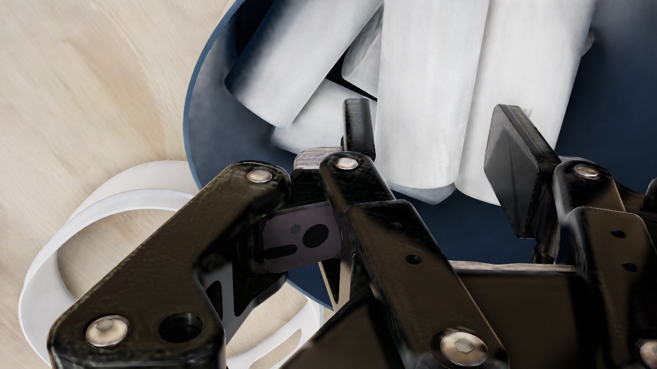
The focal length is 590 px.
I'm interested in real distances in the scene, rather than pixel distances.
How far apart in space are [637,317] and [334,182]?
0.058 metres

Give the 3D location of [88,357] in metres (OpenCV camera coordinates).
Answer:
(-0.031, 0.023, 0.077)

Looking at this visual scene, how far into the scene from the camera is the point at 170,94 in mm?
259

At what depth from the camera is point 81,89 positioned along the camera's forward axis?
25.8 cm

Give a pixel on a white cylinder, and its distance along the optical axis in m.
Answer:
[268,82], 0.203 m

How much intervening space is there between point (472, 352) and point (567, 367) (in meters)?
0.018

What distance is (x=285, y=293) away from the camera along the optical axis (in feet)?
1.050

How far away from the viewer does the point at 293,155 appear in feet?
0.830

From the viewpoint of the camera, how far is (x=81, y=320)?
0.082 metres

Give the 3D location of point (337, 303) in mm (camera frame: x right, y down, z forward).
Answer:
(2, 24, 118)

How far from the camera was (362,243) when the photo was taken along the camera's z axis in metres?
0.095

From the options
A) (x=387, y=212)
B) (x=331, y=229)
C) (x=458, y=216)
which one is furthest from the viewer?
(x=458, y=216)

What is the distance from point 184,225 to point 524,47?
127 millimetres

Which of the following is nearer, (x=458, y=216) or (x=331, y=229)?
(x=331, y=229)

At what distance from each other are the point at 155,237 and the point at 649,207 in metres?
0.099

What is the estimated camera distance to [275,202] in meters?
0.115

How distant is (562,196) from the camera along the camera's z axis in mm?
118

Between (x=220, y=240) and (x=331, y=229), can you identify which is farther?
(x=331, y=229)
